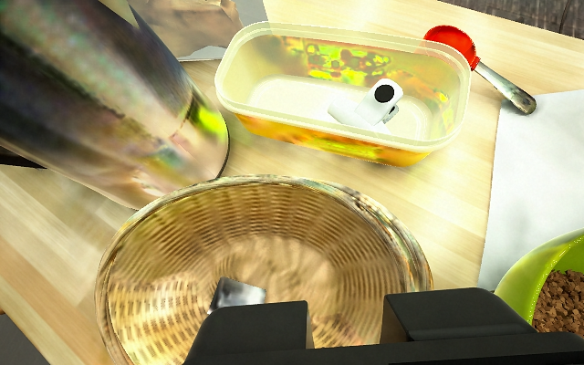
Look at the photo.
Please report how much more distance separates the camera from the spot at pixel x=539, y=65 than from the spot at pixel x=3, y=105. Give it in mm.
about 166 mm

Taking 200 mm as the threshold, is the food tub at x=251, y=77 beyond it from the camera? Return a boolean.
true

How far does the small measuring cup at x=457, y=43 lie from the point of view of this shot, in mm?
about 288 mm

